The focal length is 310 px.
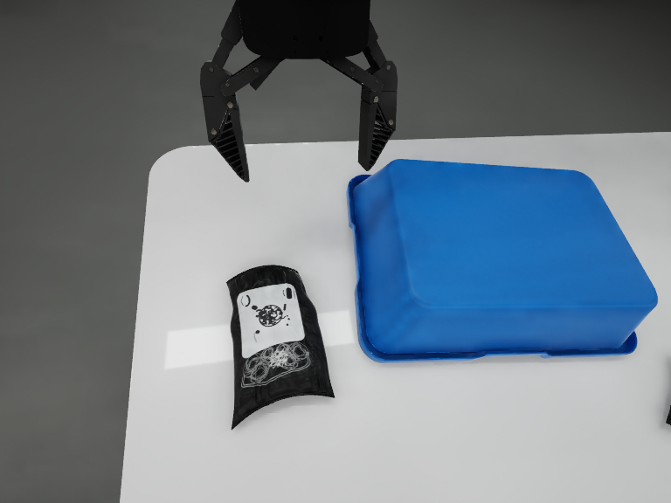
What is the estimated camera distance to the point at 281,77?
1.685m

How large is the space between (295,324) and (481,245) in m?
0.195

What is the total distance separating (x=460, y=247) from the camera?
0.296m

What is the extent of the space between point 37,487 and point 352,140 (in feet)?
5.245

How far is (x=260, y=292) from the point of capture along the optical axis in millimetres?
298

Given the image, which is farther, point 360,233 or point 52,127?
point 52,127

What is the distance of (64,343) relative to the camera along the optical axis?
931 millimetres

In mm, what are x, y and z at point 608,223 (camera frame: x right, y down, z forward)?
(299, -30, 338)

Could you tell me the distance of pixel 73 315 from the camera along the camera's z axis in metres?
0.972

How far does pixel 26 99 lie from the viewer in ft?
4.490

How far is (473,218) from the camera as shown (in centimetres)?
31.6

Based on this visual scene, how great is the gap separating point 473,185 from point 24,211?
149.9 centimetres

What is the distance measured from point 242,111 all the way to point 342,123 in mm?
495

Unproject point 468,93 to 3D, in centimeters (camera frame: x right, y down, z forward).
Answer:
(79.8, -94.4, 184.6)

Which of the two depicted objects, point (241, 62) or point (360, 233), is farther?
point (241, 62)

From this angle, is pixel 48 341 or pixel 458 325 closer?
pixel 458 325

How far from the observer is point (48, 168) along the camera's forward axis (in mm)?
1215
